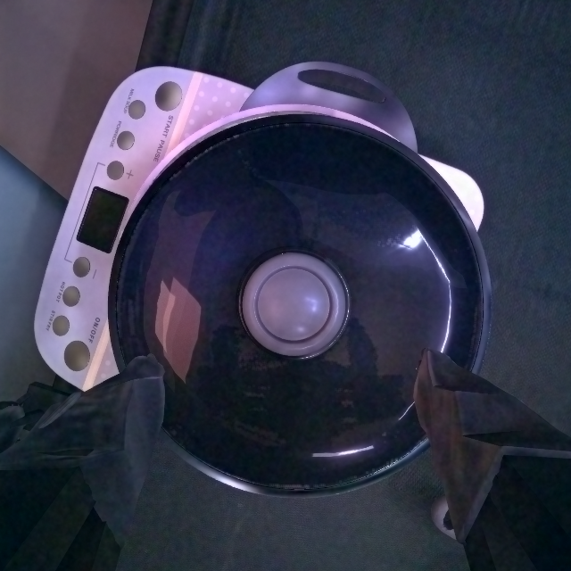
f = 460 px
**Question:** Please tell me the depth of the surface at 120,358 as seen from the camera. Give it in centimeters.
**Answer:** I'd estimate 14.4 centimeters.

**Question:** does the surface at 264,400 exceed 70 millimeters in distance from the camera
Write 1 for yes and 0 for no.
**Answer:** 1

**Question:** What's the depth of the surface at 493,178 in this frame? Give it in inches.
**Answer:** Around 9.4 inches.

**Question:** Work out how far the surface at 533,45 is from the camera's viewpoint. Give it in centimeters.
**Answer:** I'd say 23.3 centimeters.

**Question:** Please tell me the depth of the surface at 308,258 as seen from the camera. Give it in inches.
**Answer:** The depth is 4.7 inches.

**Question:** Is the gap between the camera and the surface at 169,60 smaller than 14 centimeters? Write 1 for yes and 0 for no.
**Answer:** 0

